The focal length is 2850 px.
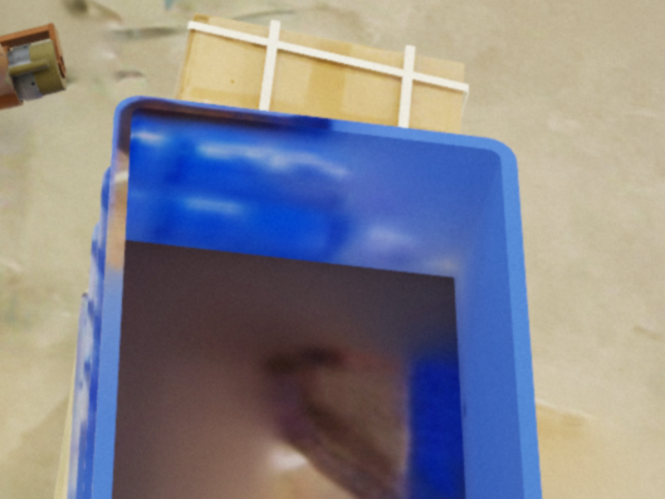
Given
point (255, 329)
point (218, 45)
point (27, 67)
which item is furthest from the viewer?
point (218, 45)

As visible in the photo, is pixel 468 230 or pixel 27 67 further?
pixel 468 230

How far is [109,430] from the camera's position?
2.99 meters

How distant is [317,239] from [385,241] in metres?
0.08

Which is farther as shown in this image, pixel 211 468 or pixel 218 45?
pixel 218 45

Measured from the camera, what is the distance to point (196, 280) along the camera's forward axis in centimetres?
344.7

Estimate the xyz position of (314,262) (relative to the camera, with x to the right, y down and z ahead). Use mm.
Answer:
(-22, 15, 3502)

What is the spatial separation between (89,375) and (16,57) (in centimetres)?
38.3

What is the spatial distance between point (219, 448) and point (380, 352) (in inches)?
10.11

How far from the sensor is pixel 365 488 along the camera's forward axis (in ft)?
10.78

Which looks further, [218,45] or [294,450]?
[218,45]

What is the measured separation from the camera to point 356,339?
3.43 m

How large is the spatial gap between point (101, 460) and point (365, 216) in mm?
621

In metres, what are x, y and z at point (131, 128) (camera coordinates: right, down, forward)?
(-0.235, -0.141, 3.325)

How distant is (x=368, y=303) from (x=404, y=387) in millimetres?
133

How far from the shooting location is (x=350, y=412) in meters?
3.35

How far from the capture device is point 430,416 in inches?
132.80

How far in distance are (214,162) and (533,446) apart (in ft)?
1.85

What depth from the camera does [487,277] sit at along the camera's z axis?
335.4 centimetres

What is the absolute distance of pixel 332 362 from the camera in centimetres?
340.1

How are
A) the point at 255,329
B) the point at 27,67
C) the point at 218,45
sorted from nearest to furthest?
the point at 27,67 → the point at 255,329 → the point at 218,45

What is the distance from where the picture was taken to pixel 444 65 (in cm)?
377.7

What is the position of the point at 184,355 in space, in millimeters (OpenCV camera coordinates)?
(-175, 125, 3366)
